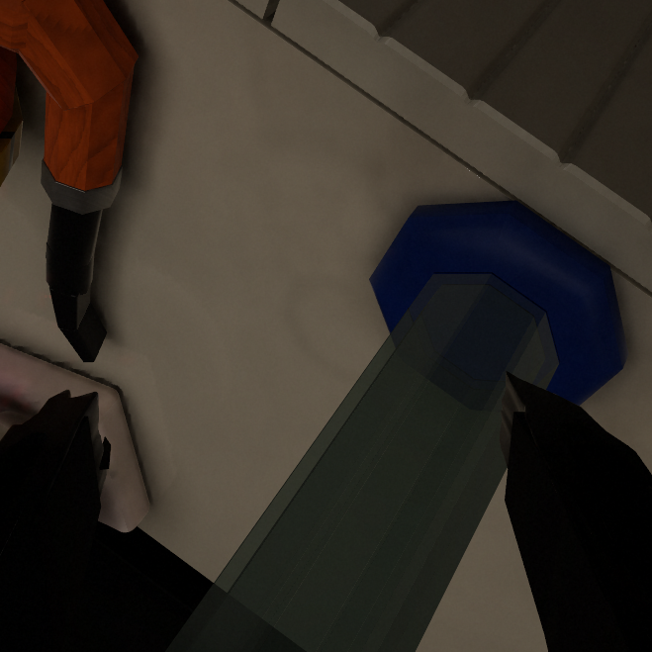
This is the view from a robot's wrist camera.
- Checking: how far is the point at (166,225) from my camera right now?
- 0.280 meters.
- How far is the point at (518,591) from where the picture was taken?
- 0.311 meters.
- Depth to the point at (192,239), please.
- 0.279 meters.
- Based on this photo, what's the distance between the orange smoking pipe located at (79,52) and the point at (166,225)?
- 0.072 meters.
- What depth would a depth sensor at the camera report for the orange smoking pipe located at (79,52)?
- 0.218 meters.
